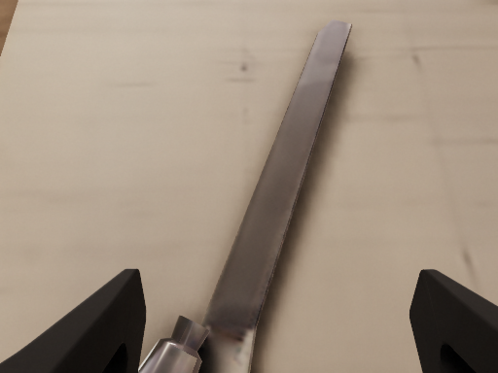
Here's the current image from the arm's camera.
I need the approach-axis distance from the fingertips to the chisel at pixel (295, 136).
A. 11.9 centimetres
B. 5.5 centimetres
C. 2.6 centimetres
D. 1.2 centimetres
A.

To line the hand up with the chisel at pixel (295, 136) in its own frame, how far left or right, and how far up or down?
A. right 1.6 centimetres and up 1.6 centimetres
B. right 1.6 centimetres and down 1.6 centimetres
B.

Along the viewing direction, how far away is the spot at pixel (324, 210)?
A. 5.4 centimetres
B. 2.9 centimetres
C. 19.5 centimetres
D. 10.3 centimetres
C.

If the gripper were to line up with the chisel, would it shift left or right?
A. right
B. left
A.

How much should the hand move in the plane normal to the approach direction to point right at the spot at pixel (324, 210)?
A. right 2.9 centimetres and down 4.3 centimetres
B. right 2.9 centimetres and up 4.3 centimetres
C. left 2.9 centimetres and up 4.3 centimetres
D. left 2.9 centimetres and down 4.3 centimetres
A.

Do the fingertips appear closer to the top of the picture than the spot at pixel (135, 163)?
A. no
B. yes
A.

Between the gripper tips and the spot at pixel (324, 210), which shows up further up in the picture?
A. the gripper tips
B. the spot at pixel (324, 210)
B.

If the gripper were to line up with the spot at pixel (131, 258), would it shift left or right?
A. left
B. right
A.

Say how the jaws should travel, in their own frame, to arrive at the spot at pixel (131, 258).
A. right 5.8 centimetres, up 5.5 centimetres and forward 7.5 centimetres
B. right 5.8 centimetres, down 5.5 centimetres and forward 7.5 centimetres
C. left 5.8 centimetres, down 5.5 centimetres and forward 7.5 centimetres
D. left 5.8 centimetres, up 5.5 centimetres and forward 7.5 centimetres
C.

